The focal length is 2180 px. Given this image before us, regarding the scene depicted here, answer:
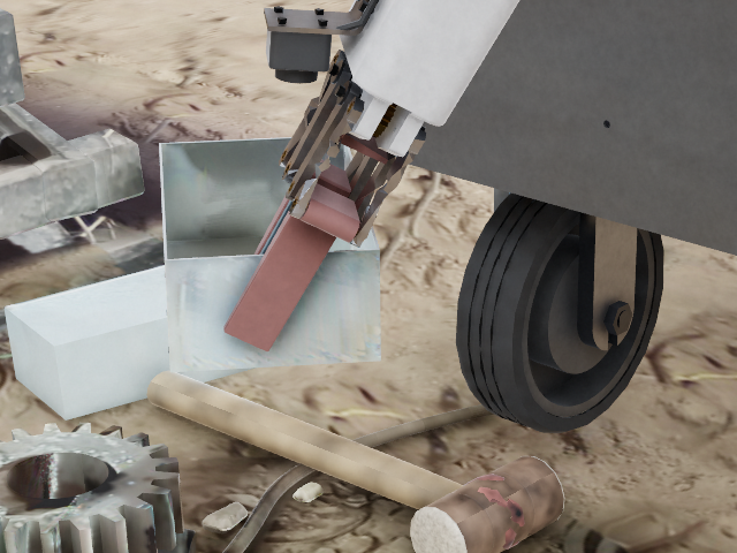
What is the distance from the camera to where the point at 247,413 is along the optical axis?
1.417 m

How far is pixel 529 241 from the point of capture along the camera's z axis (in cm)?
131.5

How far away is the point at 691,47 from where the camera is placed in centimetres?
114.7

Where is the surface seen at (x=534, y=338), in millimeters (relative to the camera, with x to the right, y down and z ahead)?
(103, 38, 1355)

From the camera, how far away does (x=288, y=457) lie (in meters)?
1.392

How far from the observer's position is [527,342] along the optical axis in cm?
136.2

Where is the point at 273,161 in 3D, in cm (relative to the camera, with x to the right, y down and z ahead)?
(-4.5, -5.4, 103.5)

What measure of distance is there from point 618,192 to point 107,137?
50.0 cm

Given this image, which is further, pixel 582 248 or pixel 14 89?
pixel 14 89

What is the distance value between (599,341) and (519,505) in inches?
5.23

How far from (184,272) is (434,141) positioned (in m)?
0.422

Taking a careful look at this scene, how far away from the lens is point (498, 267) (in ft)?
4.329

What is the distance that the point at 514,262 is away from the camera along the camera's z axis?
131.4cm

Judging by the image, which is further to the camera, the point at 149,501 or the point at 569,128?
the point at 569,128

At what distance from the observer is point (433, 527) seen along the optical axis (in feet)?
4.123

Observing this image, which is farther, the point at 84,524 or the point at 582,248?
the point at 582,248

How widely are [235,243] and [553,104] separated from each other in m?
0.259

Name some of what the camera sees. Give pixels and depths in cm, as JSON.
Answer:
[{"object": "wooden handled hammer", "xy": [460, 517], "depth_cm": 125.2}, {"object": "stone", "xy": [310, 487], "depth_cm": 135.5}]
